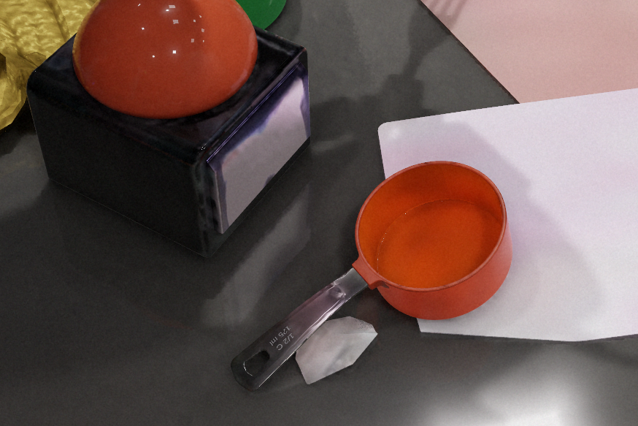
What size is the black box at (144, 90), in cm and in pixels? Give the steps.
True span ≈ 12.6 cm
Opposite edges: (70, 38), (276, 182)
Span in the image = √((276 − 70)² + (182 − 38)²) = 251 px
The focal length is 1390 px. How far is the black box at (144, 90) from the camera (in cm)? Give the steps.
Distance = focal length × true span / span in the image = 1390 × 12.6 / 251 = 69.8 cm
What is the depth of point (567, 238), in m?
0.71
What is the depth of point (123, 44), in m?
0.65
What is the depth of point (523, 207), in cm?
72.0
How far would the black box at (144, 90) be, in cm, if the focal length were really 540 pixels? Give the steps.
Distance = focal length × true span / span in the image = 540 × 12.6 / 251 = 27.1 cm
